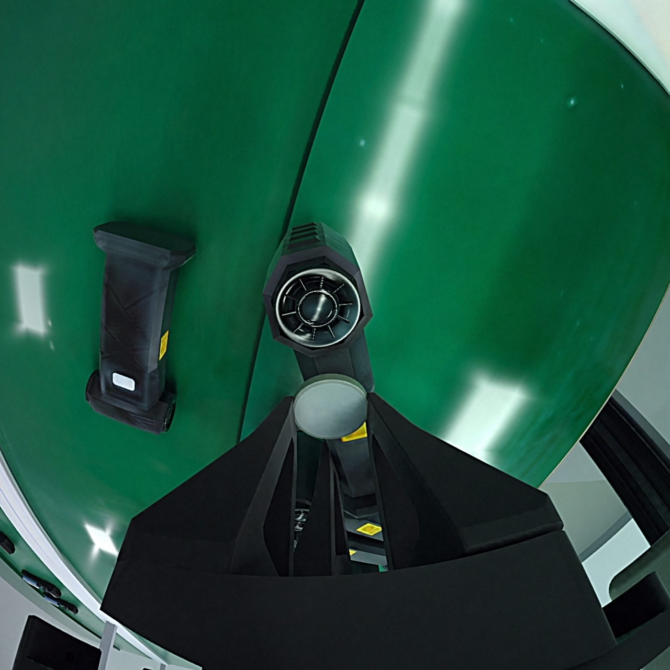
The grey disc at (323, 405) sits 11.1 cm from the camera.
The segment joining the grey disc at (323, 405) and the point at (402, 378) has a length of 13.4 cm.
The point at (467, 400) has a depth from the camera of 24.9 cm.
